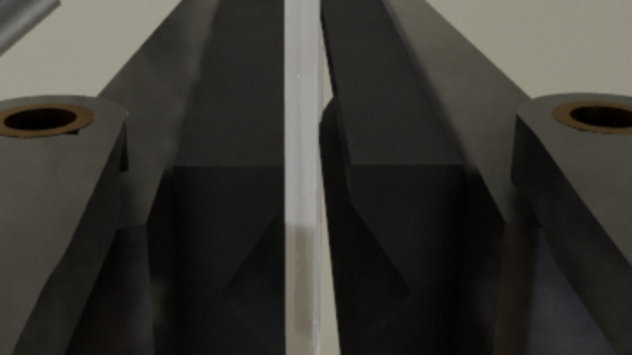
Question: please estimate depth for the point at (192,237)
Answer in centimeters. Return JSON.
Answer: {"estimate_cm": 6.5}

Question: If I'm looking through this camera, how far away is the point at (218,85) (centimeters)? Return JSON.
Answer: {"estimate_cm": 8.0}

Question: The point at (371,199) further away than the point at (209,33)? Return JSON.
Answer: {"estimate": false}

Question: Check whether the distance from the camera to the point at (567,120) is below 3 cm. Return JSON.
Answer: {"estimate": false}

